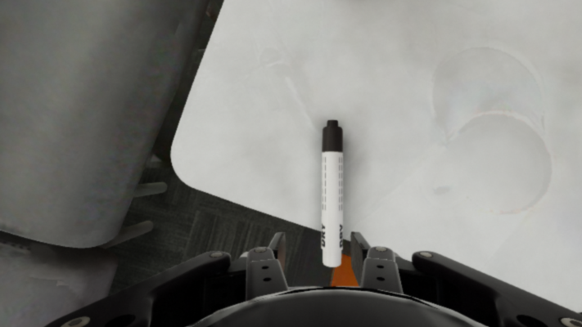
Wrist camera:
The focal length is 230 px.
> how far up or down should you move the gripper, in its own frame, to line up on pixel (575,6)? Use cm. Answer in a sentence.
Move 21.1 cm up.
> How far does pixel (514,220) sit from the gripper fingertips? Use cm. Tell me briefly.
18.0 cm.
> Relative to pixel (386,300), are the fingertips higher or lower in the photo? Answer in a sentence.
In the photo, the fingertips appear higher than pixel (386,300).
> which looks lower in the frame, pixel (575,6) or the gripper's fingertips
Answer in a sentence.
The gripper's fingertips are lower in the frame.
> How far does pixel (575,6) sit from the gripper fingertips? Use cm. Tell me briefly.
33.7 cm.
